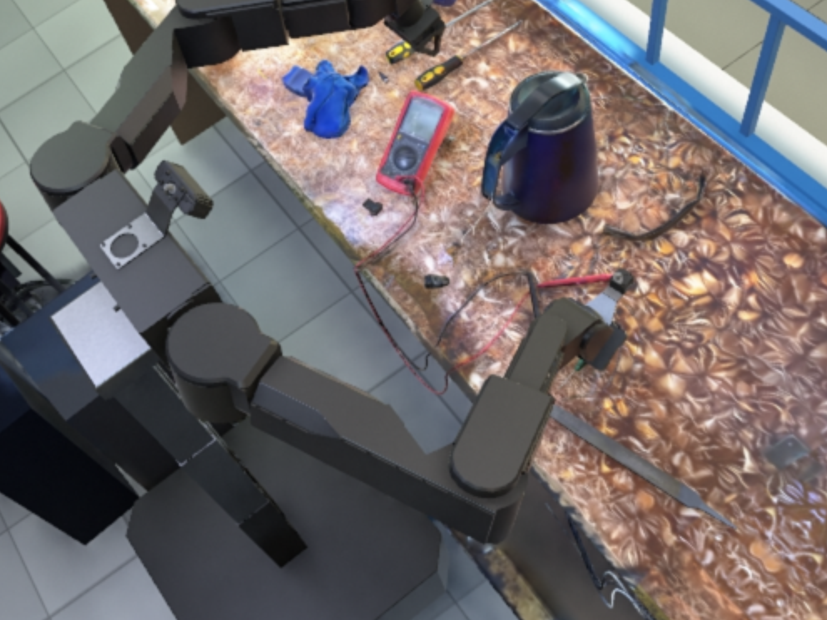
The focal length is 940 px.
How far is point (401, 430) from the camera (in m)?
1.107
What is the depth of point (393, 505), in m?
2.218
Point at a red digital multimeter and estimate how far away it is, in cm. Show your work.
Position in the image: (420, 132)
Opposite edges: (398, 193), (436, 98)
Apparent size = sqrt((436 - 398)^2 + (193 - 98)^2) = 102 px
Real size: about 17.4 cm
Depth = focal length * real size / apparent size = 940 * 17.4 / 102 = 160.4 cm
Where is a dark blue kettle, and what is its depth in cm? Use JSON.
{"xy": [563, 136], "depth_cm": 142.9}
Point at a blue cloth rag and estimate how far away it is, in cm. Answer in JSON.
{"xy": [333, 116], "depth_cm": 177.2}
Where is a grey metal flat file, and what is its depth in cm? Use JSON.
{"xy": [607, 445], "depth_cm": 139.4}
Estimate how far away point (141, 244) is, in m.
1.257
